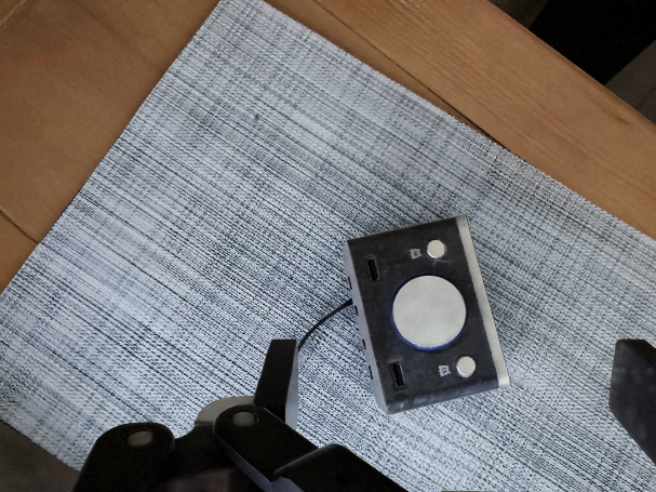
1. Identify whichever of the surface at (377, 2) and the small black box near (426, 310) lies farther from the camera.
surface at (377, 2)
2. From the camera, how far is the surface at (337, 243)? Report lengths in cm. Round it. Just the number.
38
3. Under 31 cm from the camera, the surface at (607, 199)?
nope
